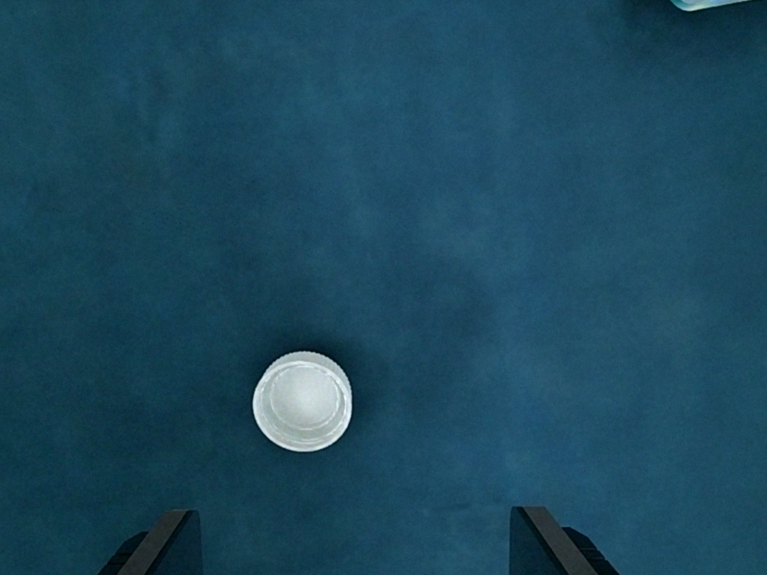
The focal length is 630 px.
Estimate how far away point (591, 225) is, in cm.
18.1
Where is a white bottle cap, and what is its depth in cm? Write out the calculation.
Position in the image: (304, 385)
Edges: (302, 351), (302, 451)
Span in pixels = 451 - 351 = 100 px
Real span ~ 3.1 cm
Distance = focal length * real span / span in pixels = 630 * 3.1 / 100 = 19.5 cm
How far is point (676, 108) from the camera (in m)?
0.171
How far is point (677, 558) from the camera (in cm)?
21.5
